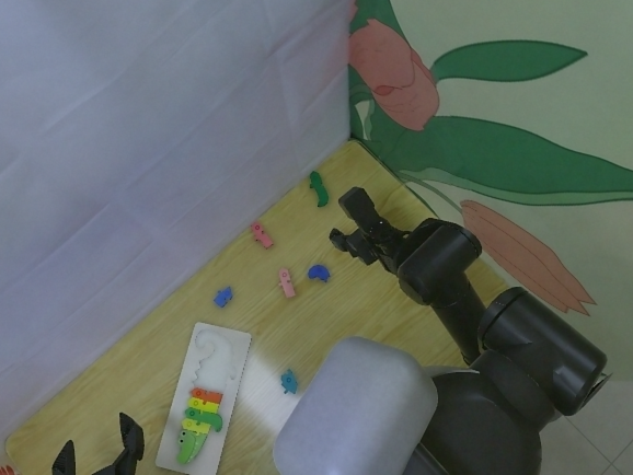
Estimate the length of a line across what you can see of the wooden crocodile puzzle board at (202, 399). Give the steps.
True size ~ 12.6 cm
Opposite edges: (175, 392), (233, 407)
Size in the image = sqrt((233 - 175)**2 + (407 - 392)**2) = 60 px
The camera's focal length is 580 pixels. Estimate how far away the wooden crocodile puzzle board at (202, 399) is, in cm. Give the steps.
Depth = focal length * true size / size in the image = 580 * 12.6 / 60 = 121.8 cm
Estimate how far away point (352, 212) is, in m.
1.00
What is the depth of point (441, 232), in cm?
91.8
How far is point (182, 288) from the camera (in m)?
1.29
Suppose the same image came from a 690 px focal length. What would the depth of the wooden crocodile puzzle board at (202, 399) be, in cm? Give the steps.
Depth = focal length * true size / size in the image = 690 * 12.6 / 60 = 144.9 cm
